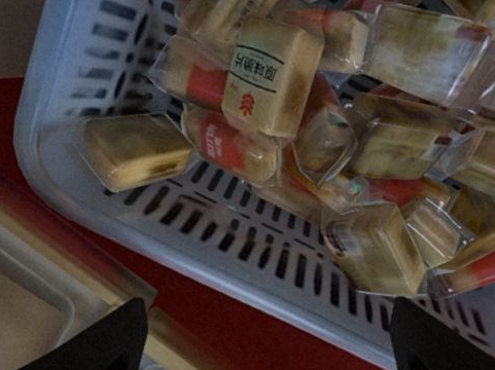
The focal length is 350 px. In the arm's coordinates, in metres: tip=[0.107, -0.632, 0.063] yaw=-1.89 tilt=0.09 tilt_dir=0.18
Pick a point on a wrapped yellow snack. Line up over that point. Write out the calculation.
Wrapped yellow snack: at (212, 46)
Spot straight below the gripper: (281, 170)
Offset right in the picture: about -0.048 m
Offset up in the picture: about 0.083 m
Picture right, in the arm's axes = (cos(yaw), sin(yaw)) = (cos(-1.89), sin(-1.89)) = (-0.314, -0.949)
Picture up, in the arm's axes = (-sin(yaw), cos(yaw)) = (0.949, -0.314)
Move = offset right * picture right + offset up * picture up = -0.048 * (-0.314, -0.949) + 0.083 * (0.949, -0.314) = (0.094, 0.019) m
Target = tip + move = (0.107, -0.632) + (0.094, 0.019) = (0.201, -0.613) m
Length of the move = sqrt(0.094^2 + 0.019^2) = 0.096 m
Lined up before the move (within 0.02 m)? 0.096 >= 0.02, so no
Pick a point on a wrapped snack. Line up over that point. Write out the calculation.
Wrapped snack: at (269, 80)
Spot straight below the gripper: (281, 170)
Offset right in the picture: about -0.009 m
Offset up in the picture: about 0.062 m
Picture right, in the arm's axes = (cos(yaw), sin(yaw)) = (cos(-1.89), sin(-1.89)) = (-0.314, -0.949)
Picture up, in the arm's axes = (-sin(yaw), cos(yaw)) = (0.949, -0.314)
Move = offset right * picture right + offset up * picture up = -0.009 * (-0.314, -0.949) + 0.062 * (0.949, -0.314) = (0.062, -0.011) m
Target = tip + move = (0.107, -0.632) + (0.062, -0.011) = (0.169, -0.643) m
Length of the move = sqrt(0.062^2 + (-0.011)^2) = 0.063 m
Lined up before the move (within 0.02 m)? 0.063 >= 0.02, so no
